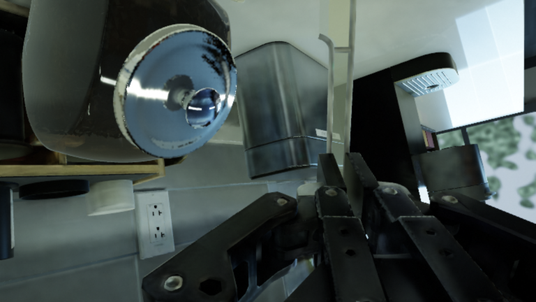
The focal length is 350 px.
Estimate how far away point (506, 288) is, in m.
0.108
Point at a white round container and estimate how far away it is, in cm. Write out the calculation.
Location: (118, 202)
Edges: (107, 181), (111, 213)
Apparent size = sqrt((111 - 107)^2 + (213 - 181)^2) = 32 px
Physical size ≈ 4.6 cm
Depth = focal length * physical size / apparent size = 350 * 4.6 / 32 = 50.3 cm
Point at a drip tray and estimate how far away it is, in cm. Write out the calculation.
Location: (428, 68)
Edges: (395, 84), (455, 64)
Apparent size = sqrt((455 - 395)^2 + (84 - 64)^2) = 63 px
Physical size ≈ 13.9 cm
Depth = focal length * physical size / apparent size = 350 * 13.9 / 63 = 77.2 cm
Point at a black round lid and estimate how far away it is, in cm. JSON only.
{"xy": [80, 189], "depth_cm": 43.1}
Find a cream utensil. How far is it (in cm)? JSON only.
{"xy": [339, 33], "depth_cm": 15.8}
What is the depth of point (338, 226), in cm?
9.9
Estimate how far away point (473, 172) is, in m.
0.777
